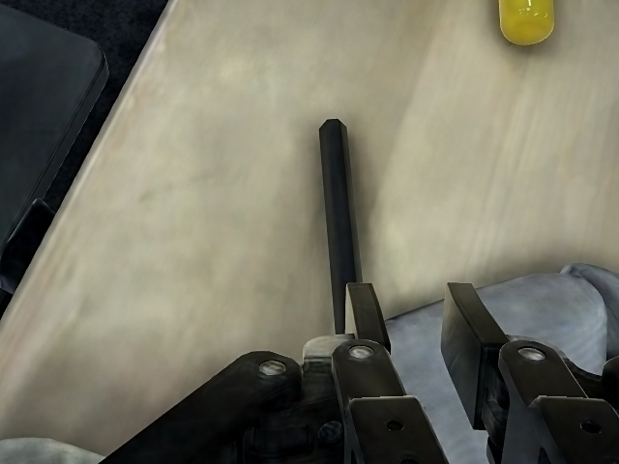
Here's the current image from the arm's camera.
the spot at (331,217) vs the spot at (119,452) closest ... The spot at (119,452).
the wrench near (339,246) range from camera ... 211 mm.
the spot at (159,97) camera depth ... 235 mm.
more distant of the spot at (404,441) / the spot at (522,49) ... The spot at (522,49).
